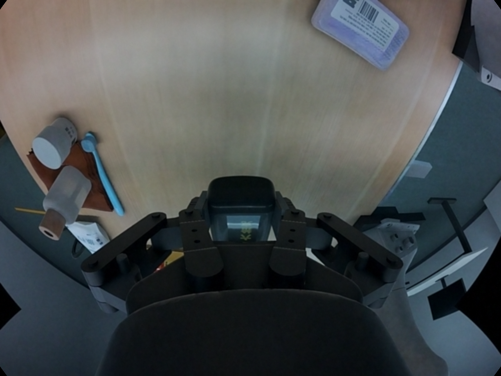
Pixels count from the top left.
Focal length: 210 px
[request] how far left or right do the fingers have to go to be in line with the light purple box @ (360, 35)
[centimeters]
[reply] For the light purple box @ (360, 35): 10.4 centimeters right.
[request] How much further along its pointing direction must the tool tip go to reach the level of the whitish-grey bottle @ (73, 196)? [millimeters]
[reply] 87 millimeters ahead.
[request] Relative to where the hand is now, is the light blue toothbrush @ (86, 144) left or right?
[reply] left
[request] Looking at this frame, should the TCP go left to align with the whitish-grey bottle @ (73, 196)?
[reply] Yes
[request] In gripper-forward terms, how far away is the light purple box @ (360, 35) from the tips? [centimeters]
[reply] Something like 1.5 centimeters.
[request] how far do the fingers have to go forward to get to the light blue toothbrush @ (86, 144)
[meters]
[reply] About 0.085 meters.
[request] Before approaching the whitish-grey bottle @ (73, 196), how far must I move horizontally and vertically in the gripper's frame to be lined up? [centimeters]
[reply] To center the whitish-grey bottle @ (73, 196) on the tool axis, the gripper moves 24.9 centimeters left and 2.4 centimeters down.
